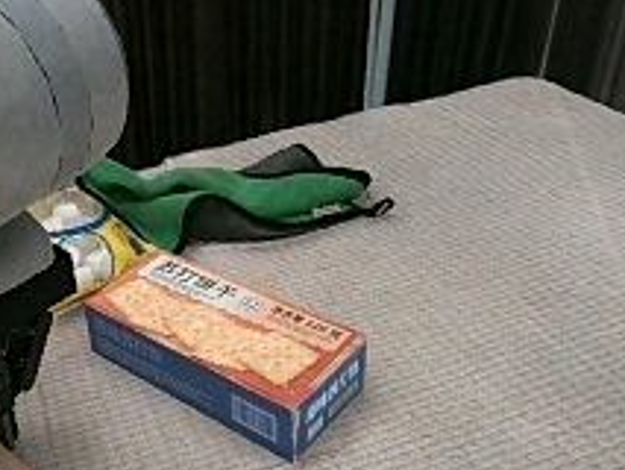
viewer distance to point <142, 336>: 54.3 cm
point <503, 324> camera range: 65.1 cm
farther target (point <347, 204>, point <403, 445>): Point <347, 204>
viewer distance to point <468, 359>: 61.2 cm
